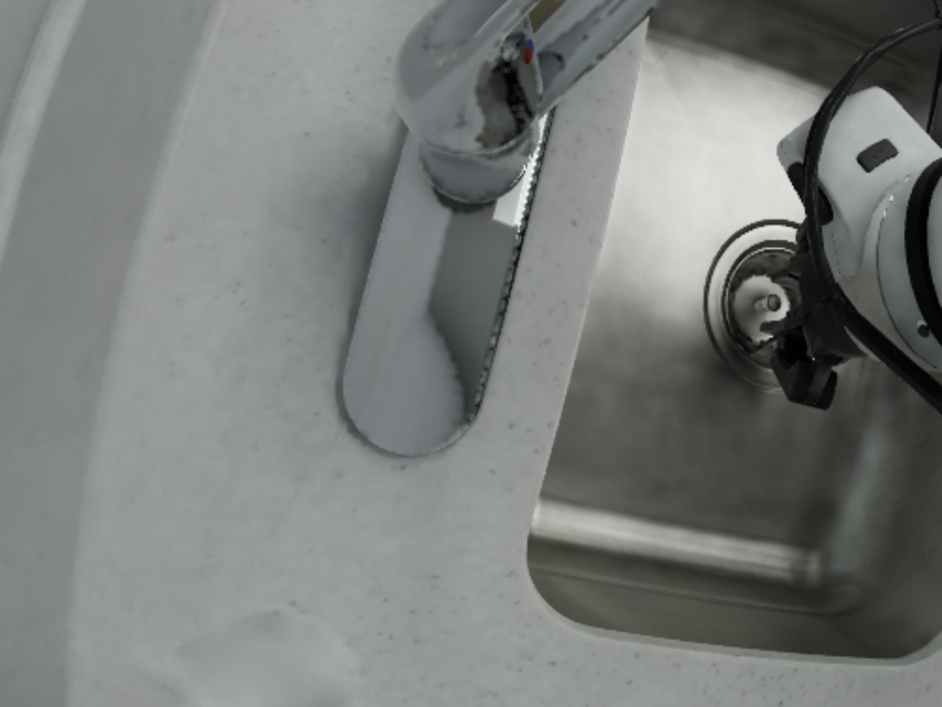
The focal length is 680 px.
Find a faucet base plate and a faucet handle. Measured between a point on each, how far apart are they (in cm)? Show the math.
Faucet base plate: pixel (460, 302), depth ≈ 26.9 cm
Faucet handle: pixel (490, 124), depth ≈ 19.4 cm
Gap across the image ≈ 5.3 cm
Depth gap = 26.9 - 19.4 = 7.5 cm
Straight-line distance = sqrt(gap across the image^2 + depth gap^2) = sqrt(5.3^2 + 7.5^2) = 9.2 cm
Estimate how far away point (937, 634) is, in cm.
29.4
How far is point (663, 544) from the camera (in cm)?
42.2
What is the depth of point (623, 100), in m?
0.29
